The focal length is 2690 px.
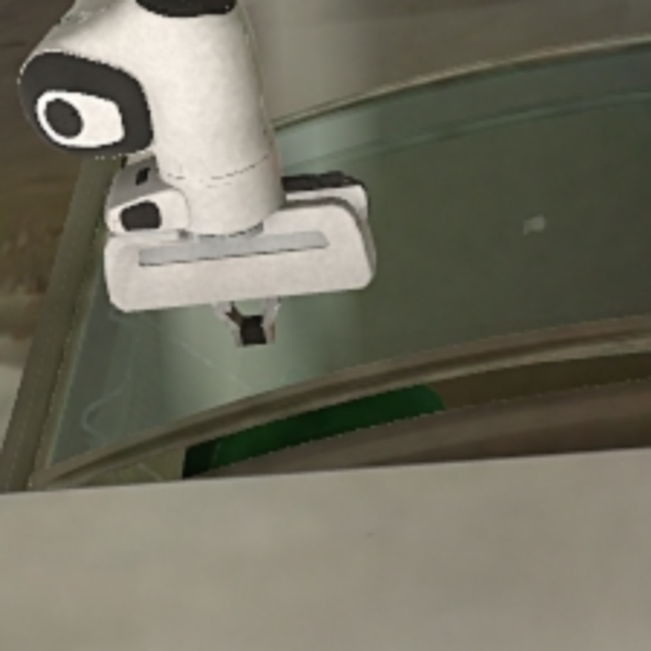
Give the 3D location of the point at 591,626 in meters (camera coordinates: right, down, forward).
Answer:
(0.159, 0.179, 1.600)

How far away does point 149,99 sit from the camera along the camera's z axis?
1.915m

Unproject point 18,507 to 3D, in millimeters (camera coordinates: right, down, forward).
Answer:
(-207, 123, 1813)

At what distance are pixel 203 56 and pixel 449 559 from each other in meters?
0.423

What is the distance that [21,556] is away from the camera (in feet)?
5.775

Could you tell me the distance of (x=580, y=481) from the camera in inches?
68.20

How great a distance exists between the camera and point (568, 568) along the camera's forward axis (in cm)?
165.4

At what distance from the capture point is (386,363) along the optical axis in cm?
200.0

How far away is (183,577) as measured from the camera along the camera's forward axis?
5.609 ft

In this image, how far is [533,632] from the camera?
160.4 centimetres

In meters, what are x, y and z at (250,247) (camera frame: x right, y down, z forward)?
(-0.056, -0.058, 1.994)

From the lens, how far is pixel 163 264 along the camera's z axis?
2005 millimetres

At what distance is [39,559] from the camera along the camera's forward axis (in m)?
1.754
